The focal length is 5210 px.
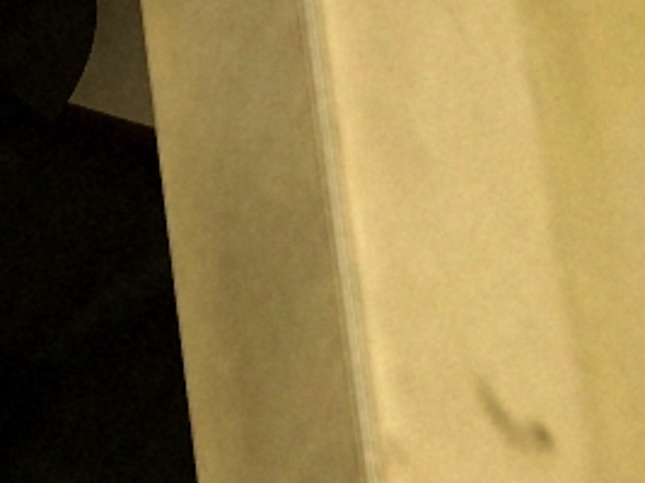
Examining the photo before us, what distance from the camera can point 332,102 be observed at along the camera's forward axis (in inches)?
16.22

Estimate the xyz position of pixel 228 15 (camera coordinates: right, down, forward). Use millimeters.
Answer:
(-8, -18, 423)

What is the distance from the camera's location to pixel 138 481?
607 millimetres

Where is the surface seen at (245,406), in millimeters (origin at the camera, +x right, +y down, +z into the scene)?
(-6, 13, 412)

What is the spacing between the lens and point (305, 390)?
40.6cm

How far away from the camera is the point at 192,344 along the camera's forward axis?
0.42m

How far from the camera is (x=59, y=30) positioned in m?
0.58

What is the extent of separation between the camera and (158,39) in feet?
1.41

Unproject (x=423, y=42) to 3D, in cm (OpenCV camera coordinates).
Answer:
(0.8, -1.6, 42.2)

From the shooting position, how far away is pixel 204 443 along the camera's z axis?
415mm

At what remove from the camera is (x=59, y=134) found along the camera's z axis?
0.59m

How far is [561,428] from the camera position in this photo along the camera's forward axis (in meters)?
0.41
